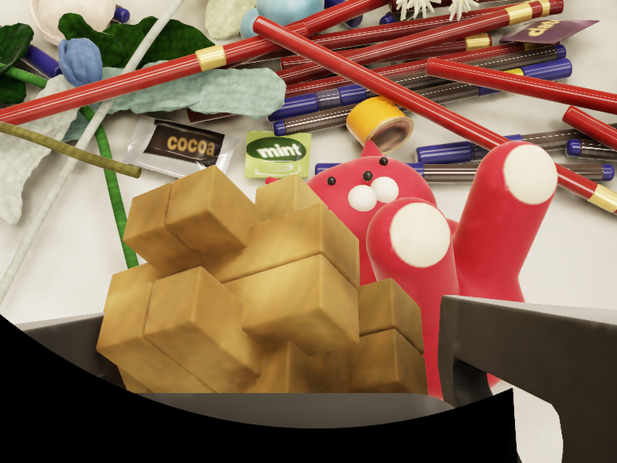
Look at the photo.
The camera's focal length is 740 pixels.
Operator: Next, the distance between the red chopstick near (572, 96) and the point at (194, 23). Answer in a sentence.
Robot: A straight line from the red chopstick near (572, 96) to the point at (194, 23) would be 18.6 cm long.
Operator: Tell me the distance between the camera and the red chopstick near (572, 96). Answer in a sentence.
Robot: The red chopstick near (572, 96) sits 31.1 cm from the camera.
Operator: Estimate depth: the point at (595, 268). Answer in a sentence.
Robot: The distance from the camera to the point at (595, 268) is 29.1 cm.
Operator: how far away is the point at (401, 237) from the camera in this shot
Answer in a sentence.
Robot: The estimated depth of the point at (401, 237) from the camera is 19.0 cm.
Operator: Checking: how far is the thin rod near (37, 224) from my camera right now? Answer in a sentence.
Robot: From the look of it, the thin rod near (37, 224) is 28.8 cm from the camera.
